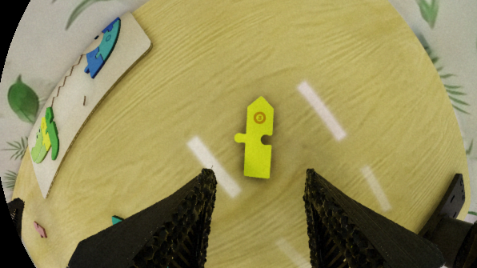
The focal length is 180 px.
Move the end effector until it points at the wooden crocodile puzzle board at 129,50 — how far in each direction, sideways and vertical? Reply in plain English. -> It needs 146 millimeters left and 76 millimeters up.
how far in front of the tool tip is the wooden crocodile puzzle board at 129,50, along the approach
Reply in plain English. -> Something like 101 millimeters.
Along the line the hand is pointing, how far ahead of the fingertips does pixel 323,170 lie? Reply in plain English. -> That'd be 43 millimeters.
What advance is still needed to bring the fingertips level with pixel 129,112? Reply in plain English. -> About 66 millimeters.
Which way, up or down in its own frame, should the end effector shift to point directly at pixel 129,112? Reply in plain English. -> In the end effector's frame, the vertical direction toward pixel 129,112 is up.
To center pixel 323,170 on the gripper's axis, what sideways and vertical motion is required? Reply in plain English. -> Move the gripper 57 millimeters right and 33 millimeters down.
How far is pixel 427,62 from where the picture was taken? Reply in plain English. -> Somewhere near 167 millimeters.
